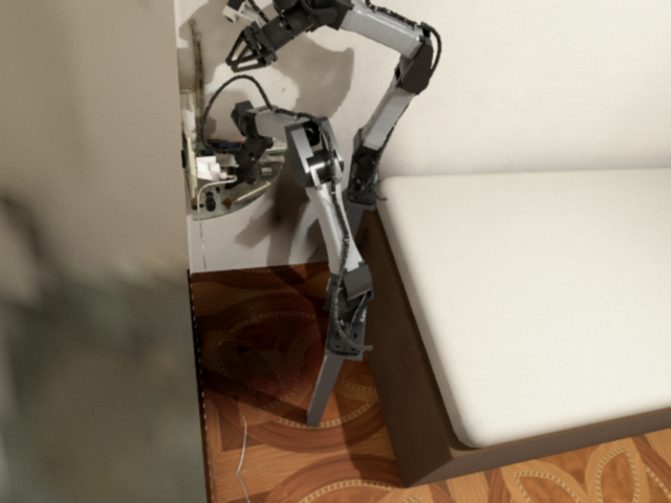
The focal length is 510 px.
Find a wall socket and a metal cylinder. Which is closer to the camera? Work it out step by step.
Wall socket: pixel (193, 179), depth ≈ 107.6 cm
Metal cylinder: pixel (259, 190), depth ≈ 137.9 cm
Comparison: 107.6 < 137.9
Closer: wall socket
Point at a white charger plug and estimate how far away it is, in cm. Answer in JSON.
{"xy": [212, 171], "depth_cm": 111.1}
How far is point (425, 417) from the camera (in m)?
1.514
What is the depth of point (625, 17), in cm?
145.2
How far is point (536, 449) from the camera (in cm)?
161.2
